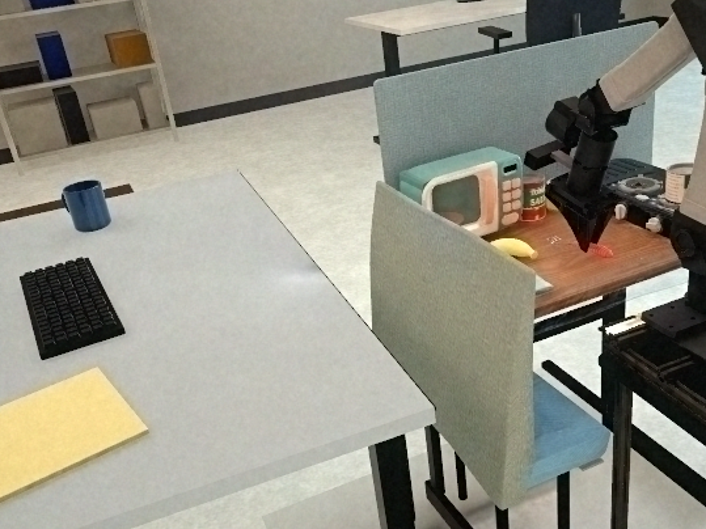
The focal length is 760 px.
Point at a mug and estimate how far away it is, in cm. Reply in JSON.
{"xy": [74, 197], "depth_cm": 163.2}
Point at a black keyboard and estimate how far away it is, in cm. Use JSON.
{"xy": [59, 314], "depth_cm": 129.0}
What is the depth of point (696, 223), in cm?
104.7
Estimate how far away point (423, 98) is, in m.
1.456
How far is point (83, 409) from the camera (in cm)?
103.1
